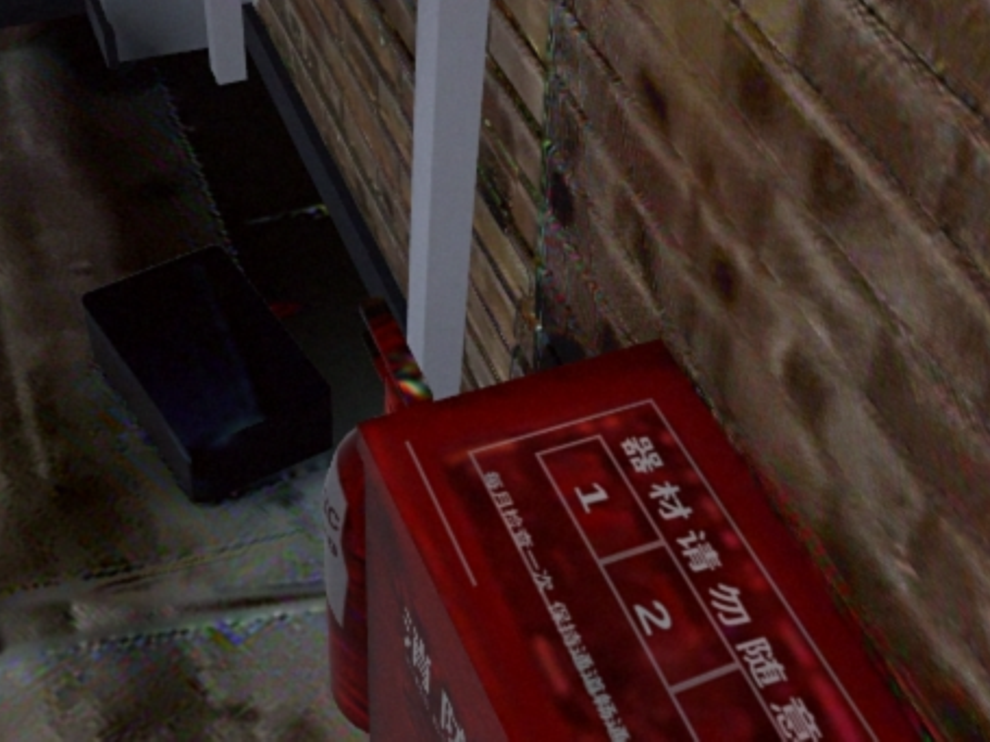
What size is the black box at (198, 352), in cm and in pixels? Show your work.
Physical span ≈ 26.9 cm
Edges: (141, 270), (280, 469)
Apparent span = √((280 - 141)² + (469 - 270)²) = 243 px
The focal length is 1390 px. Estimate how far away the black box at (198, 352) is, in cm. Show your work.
Depth = focal length × physical span / apparent span = 1390 × 26.9 / 243 = 153.9 cm
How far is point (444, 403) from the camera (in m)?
0.85
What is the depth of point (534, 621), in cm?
74.9
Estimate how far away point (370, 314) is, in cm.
100.6
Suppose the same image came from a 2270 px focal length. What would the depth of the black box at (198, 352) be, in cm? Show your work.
Depth = focal length × physical span / apparent span = 2270 × 26.9 / 243 = 251.3 cm
